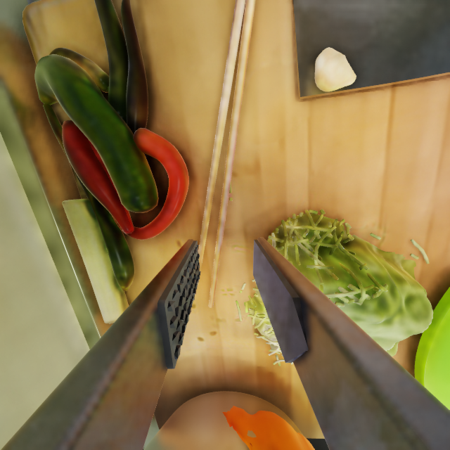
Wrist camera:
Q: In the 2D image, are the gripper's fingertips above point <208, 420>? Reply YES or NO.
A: YES
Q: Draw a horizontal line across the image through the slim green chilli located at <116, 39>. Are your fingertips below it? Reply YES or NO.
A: YES
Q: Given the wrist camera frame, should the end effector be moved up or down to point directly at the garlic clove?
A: up
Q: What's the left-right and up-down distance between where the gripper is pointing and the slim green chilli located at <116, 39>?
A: 7.2cm left and 13.9cm up
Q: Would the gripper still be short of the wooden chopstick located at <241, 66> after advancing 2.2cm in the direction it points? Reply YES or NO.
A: YES
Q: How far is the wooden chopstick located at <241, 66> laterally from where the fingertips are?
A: 1.1cm right
